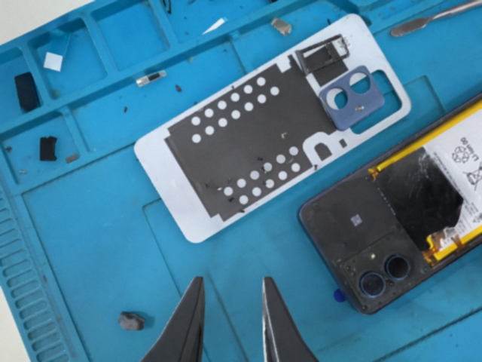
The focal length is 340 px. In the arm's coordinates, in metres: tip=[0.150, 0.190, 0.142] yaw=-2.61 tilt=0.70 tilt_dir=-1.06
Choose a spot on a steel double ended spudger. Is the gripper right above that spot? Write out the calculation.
Steel double ended spudger: pixel (398, 29)
Spot straight below the gripper: (233, 256)
Offset right in the image ~ 0.102 m
Offset up in the image ~ 0.141 m
Image right, in the arm's axes = (cos(yaw), sin(yaw)) = (cos(-2.61), sin(-2.61)) = (-0.862, -0.507)
Image up, in the arm's axes = (-sin(yaw), cos(yaw)) = (0.507, -0.862)
Move = offset right * image right + offset up * image up = 0.102 * (-0.862, -0.507) + 0.141 * (0.507, -0.862) = (-0.016, -0.173) m
New position = tip + move = (0.150, 0.190) + (-0.016, -0.173) = (0.134, 0.017) m
Length of the move = sqrt((-0.016)**2 + (-0.173)**2) = 0.174 m
Lined up (within 0.02 m)? 0.174 >= 0.02, so no
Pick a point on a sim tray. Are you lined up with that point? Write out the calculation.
Sim tray: pixel (302, 62)
Spot straight below the gripper: (233, 256)
Offset right in the image ~ 0.040 m
Offset up in the image ~ 0.117 m
Image right, in the arm's axes = (cos(yaw), sin(yaw)) = (cos(-2.61), sin(-2.61)) = (-0.862, -0.507)
Image up, in the arm's axes = (-sin(yaw), cos(yaw)) = (0.507, -0.862)
Move = offset right * image right + offset up * image up = 0.040 * (-0.862, -0.507) + 0.117 * (0.507, -0.862) = (0.025, -0.121) m
New position = tip + move = (0.150, 0.190) + (0.025, -0.121) = (0.175, 0.069) m
Length of the move = sqrt(0.025**2 + (-0.121)**2) = 0.124 m
Lined up (within 0.02 m)? 0.124 >= 0.02, so no
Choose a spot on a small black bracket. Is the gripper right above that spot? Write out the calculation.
Small black bracket: pixel (47, 143)
Spot straight below the gripper: (233, 256)
Offset right in the image ~ -0.114 m
Offset up in the image ~ 0.067 m
Image right, in the arm's axes = (cos(yaw), sin(yaw)) = (cos(-2.61), sin(-2.61)) = (-0.862, -0.507)
Image up, in the arm's axes = (-sin(yaw), cos(yaw)) = (0.507, -0.862)
Move = offset right * image right + offset up * image up = -0.114 * (-0.862, -0.507) + 0.067 * (0.507, -0.862) = (0.132, 0.000) m
New position = tip + move = (0.150, 0.190) + (0.132, 0.000) = (0.282, 0.190) m
Length of the move = sqrt(0.132**2 + 0.000**2) = 0.132 m
Lined up (within 0.02 m)? 0.132 >= 0.02, so no
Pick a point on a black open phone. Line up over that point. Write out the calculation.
Black open phone: pixel (436, 195)
Spot straight below the gripper: (233, 256)
Offset right in the image ~ 0.114 m
Offset up in the image ~ 0.036 m
Image right, in the arm's axes = (cos(yaw), sin(yaw)) = (cos(-2.61), sin(-2.61)) = (-0.862, -0.507)
Image up, in the arm's axes = (-sin(yaw), cos(yaw)) = (0.507, -0.862)
Move = offset right * image right + offset up * image up = 0.114 * (-0.862, -0.507) + 0.036 * (0.507, -0.862) = (-0.080, -0.089) m
New position = tip + move = (0.150, 0.190) + (-0.080, -0.089) = (0.070, 0.101) m
Length of the move = sqrt((-0.080)**2 + (-0.089)**2) = 0.120 m
Lined up already (within 0.02 m)? 0.120 >= 0.02, so no
